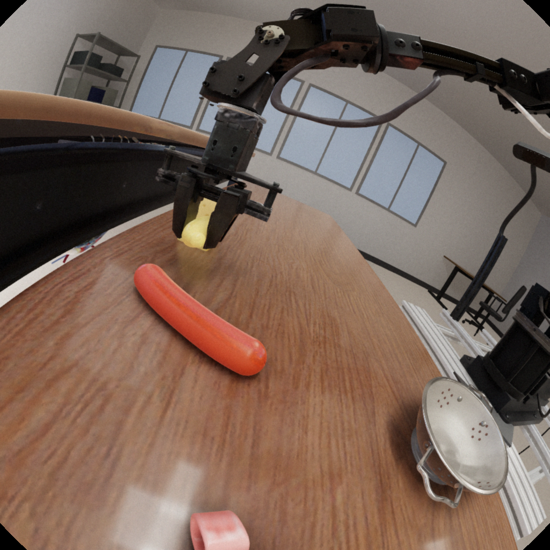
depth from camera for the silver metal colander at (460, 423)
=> 15.0 centimetres.
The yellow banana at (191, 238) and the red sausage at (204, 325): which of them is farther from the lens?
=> The yellow banana.
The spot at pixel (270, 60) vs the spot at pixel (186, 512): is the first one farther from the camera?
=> Yes.
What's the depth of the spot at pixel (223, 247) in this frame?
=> 31.0 centimetres.
